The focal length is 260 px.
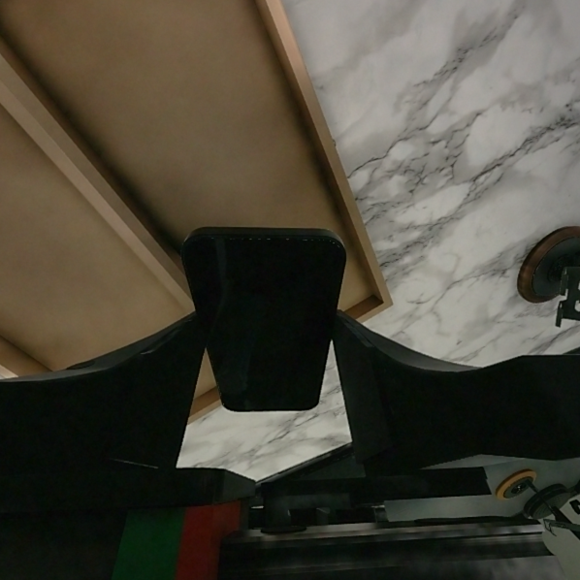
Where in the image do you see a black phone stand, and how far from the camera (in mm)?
(534, 283), 303 mm

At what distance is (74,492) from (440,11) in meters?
0.29

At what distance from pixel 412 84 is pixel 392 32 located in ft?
0.12

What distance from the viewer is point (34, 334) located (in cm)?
20.8

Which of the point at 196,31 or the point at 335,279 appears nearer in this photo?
the point at 335,279

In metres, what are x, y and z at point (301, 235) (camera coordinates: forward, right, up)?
(0.108, 0.005, 0.022)

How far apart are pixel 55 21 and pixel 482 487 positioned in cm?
27.3

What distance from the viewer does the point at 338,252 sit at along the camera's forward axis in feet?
0.37

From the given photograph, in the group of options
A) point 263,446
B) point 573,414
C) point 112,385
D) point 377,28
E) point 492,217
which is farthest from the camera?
point 263,446

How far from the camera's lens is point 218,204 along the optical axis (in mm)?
199

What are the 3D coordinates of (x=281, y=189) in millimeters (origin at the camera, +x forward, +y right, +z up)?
(204, -6, 77)

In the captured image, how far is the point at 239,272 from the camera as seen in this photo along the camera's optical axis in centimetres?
11.7

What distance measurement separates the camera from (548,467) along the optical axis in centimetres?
55.7

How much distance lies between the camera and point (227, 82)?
172 millimetres

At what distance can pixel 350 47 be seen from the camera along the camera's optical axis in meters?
0.18

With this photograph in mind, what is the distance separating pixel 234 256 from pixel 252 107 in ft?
0.42

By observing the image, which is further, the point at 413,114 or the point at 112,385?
the point at 413,114

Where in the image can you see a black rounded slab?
(273, 357)

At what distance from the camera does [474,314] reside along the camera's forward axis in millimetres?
316
